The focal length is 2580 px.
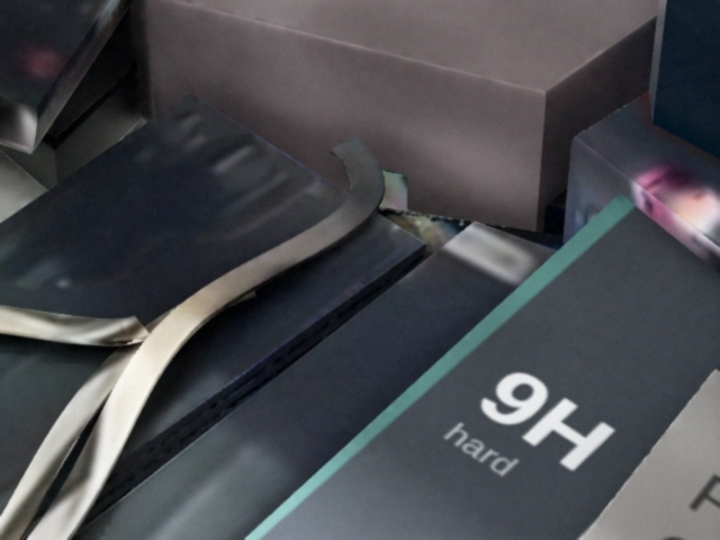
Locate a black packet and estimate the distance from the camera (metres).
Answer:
(115, 482), 0.486 metres

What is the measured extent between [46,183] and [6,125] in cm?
4.5

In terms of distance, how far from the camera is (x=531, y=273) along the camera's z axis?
1.705ft

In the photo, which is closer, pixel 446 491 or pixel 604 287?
pixel 446 491

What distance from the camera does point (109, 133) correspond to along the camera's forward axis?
1.893 feet

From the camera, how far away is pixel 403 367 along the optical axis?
19.74 inches

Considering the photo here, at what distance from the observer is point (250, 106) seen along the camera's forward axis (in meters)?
0.563

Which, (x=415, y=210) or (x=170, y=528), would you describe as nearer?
(x=170, y=528)

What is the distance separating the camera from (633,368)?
1.597 feet

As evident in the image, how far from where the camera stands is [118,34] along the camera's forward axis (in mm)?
565

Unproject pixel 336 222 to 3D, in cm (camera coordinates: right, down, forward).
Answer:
(-0.5, -1.0, 52.5)

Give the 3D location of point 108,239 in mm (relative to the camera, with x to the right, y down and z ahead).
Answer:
(-51, -6, 526)

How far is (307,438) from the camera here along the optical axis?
19.22 inches

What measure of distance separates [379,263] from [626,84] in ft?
0.226

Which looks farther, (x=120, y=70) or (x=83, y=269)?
(x=120, y=70)

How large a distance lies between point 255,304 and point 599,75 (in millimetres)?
88

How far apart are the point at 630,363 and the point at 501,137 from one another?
7.1 cm

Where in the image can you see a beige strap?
(95, 462)

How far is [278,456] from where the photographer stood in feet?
1.591
